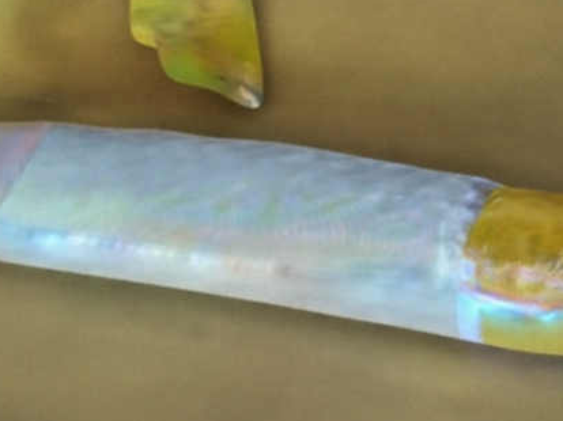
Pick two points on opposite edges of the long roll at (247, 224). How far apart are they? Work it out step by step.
True size ≈ 7.4 cm
Endpoints: (236, 297), (260, 141)
Apparent size = √((260 − 236)² + (297 − 141)²) = 158 px
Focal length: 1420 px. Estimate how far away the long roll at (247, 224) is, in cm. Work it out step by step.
Depth = focal length × true size ÷ apparent size = 1420 × 7.4 ÷ 158 = 66.5 cm
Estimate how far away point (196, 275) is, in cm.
65.5
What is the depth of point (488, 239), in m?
0.62
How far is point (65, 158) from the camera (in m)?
0.69
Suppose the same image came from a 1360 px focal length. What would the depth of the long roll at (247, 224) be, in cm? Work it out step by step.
Depth = focal length × true size ÷ apparent size = 1360 × 7.4 ÷ 158 = 63.7 cm
